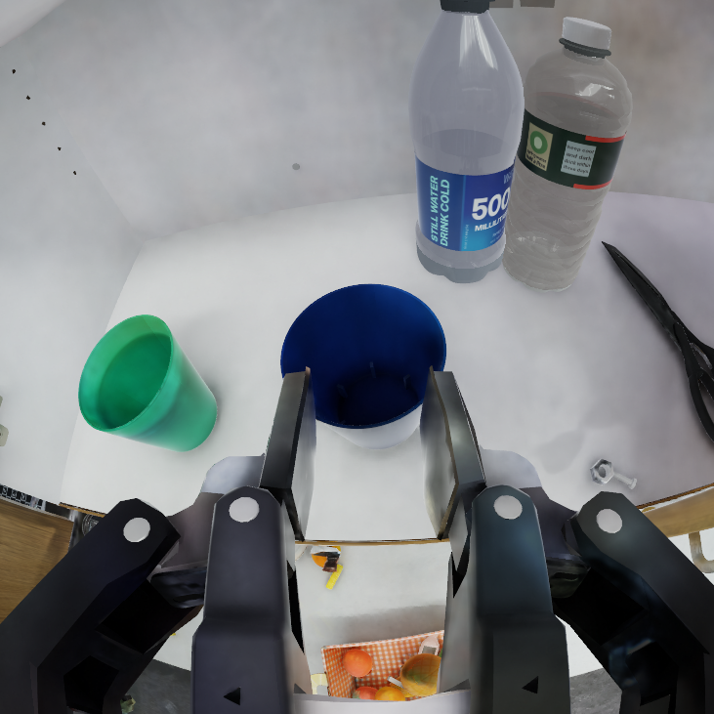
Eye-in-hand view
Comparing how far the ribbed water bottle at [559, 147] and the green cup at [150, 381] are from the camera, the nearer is the ribbed water bottle.
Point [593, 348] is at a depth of 24 cm.
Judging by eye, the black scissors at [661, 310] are 24 cm from the camera.
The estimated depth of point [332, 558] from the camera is 62 cm.
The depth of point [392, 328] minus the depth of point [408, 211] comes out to -12 cm.
